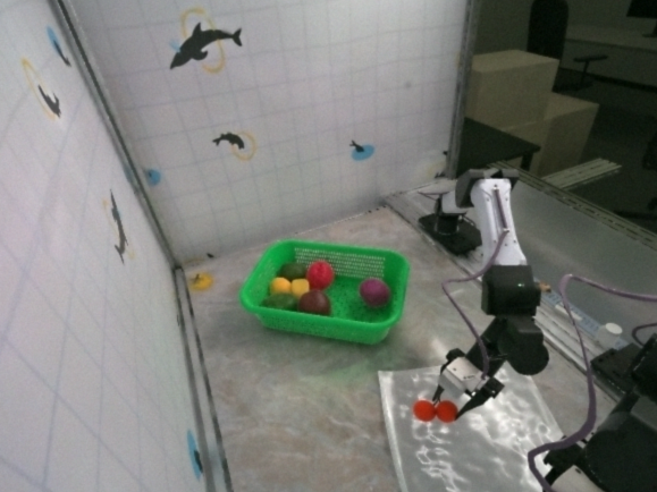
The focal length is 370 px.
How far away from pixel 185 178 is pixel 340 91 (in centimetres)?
51.0

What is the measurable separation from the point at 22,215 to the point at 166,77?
0.692 m

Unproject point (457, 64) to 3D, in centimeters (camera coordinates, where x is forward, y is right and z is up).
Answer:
(121.3, 41.8, 58.6)

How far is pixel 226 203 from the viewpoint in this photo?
1.142 meters

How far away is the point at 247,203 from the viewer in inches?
46.12

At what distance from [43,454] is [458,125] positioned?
53.41 inches

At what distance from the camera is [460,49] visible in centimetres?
118.9

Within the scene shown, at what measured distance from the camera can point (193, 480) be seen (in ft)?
1.934

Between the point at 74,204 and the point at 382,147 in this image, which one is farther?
the point at 382,147

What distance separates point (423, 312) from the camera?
904mm

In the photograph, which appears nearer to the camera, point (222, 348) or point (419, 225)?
point (222, 348)

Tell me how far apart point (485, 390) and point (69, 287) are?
24.31 inches

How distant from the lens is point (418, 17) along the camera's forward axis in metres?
1.081

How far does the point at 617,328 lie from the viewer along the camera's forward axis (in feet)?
2.515

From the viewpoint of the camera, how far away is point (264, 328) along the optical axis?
904mm

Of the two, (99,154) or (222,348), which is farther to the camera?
(222,348)

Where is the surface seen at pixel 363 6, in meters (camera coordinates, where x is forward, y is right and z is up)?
(1.007, 0.094, 0.634)
